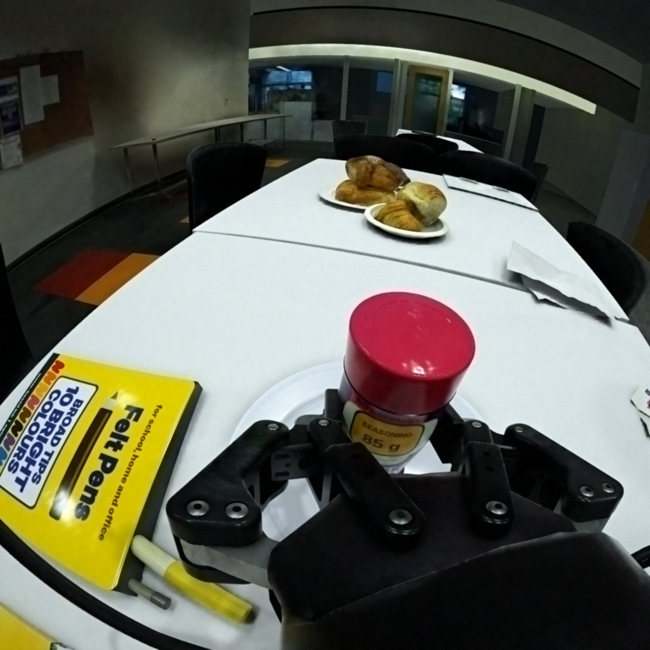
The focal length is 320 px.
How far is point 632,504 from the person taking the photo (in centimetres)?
14.5

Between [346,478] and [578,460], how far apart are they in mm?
85

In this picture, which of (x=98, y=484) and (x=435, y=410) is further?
(x=98, y=484)

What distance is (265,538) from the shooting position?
2.62 inches

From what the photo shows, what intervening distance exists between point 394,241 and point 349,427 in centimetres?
39.5

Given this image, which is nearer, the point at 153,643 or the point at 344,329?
the point at 153,643

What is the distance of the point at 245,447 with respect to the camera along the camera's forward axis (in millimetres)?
94

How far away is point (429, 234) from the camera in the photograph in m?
0.464

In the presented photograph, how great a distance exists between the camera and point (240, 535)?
0.061 m

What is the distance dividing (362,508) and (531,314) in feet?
1.239

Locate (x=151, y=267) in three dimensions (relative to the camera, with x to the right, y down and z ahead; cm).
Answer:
(-23.6, -7.8, 38.6)

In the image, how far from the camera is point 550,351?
0.291 meters

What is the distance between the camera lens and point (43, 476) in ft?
0.456

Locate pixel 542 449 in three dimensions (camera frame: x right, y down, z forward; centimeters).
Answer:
(8.1, 4.6, 9.3)

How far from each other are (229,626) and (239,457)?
12.4cm

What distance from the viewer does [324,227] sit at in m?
0.500

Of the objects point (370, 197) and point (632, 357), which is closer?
point (632, 357)

